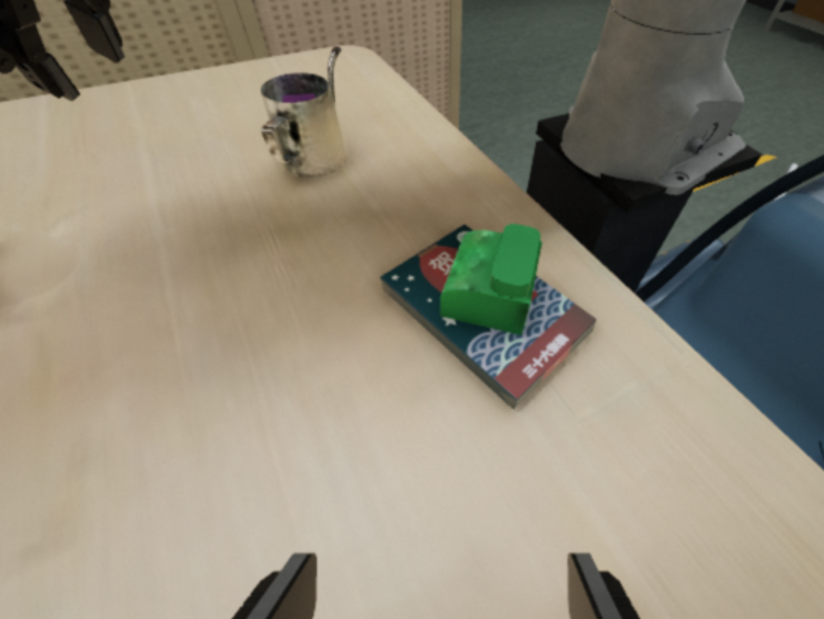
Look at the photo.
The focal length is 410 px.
(1) Within 0.02 m, is the end effector aimed at pixel 400,511?
Solution: No.
(2) Aligning with the green block at 476,275. Lateral correction? Vertical correction?
Solution: 0.014 m right, 0.113 m up.
(3) Say the move that gets the fingers lined up with the silver metal pot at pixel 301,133.
Solution: 0.154 m left, 0.259 m up.
(4) What's the camera depth reading for the green block at 476,275?
Solution: 0.283 m.
